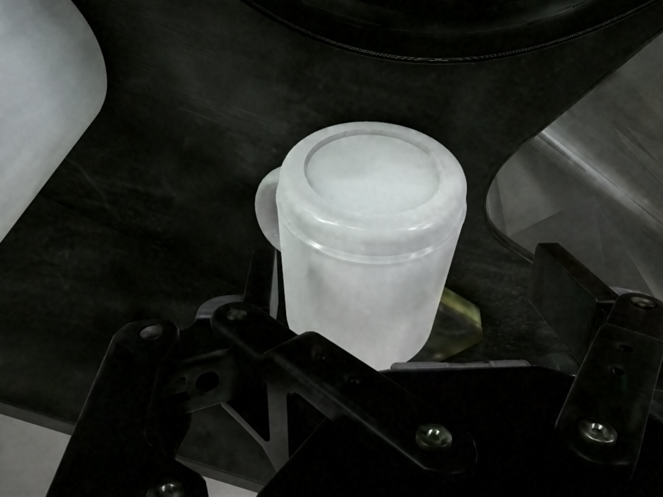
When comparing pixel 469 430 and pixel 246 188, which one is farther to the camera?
pixel 246 188

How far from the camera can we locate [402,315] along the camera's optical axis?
180mm

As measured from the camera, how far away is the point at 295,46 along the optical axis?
0.582ft

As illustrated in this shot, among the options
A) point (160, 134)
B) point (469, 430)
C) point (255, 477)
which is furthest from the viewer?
point (255, 477)

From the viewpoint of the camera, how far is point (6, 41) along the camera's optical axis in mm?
142

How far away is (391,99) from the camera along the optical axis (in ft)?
0.619

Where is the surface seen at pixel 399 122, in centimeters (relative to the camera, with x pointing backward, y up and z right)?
(-19.6, 5.1, 2.8)

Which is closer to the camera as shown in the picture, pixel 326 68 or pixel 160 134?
pixel 326 68

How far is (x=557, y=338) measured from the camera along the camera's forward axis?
0.292 meters

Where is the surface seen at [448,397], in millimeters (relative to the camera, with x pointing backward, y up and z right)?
(-91, -28, 22)

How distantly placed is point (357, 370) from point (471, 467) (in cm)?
2.6

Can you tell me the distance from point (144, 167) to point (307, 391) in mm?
178

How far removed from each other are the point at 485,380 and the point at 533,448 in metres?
0.018

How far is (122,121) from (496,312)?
0.726ft

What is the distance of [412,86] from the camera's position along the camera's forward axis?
0.603 feet

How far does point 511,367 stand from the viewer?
0.099 meters

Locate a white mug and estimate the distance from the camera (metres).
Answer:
(406,199), 0.162 metres

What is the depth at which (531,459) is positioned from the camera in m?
0.078
